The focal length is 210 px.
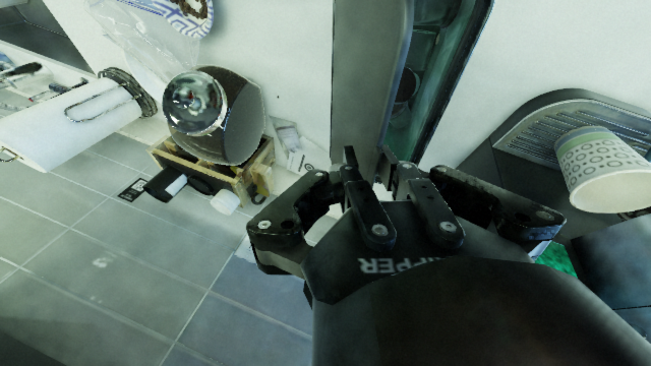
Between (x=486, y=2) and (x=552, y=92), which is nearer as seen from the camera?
(x=486, y=2)

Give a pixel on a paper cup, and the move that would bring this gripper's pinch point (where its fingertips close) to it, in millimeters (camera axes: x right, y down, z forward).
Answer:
(592, 187), offset (382, 29, 147)

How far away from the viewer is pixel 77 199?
1.872 feet

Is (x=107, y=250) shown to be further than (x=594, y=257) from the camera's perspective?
Yes

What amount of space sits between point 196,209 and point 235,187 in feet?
0.61

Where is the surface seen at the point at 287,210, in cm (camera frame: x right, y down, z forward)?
(-1.7, 1.3, 9.3)

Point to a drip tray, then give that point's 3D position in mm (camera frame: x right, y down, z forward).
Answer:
[535, 139], at (368, -76, 360)

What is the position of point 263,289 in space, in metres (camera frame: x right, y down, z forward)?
(-0.153, 0.264, 0.510)

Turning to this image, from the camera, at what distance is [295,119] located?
1.815 feet

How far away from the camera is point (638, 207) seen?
27.5cm

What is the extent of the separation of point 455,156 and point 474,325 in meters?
0.53

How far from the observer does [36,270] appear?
0.46 m

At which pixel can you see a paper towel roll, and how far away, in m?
[53,140], 0.517 m

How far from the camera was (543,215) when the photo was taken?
0.279ft

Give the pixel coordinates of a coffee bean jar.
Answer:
[241,138]

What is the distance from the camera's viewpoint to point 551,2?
10.65 inches

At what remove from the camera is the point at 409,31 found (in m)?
0.10

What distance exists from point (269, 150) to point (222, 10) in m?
0.33

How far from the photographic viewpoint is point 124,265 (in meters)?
0.49

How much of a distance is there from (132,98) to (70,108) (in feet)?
0.46

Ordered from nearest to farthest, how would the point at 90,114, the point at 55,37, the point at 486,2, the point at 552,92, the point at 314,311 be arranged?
the point at 314,311, the point at 486,2, the point at 552,92, the point at 90,114, the point at 55,37
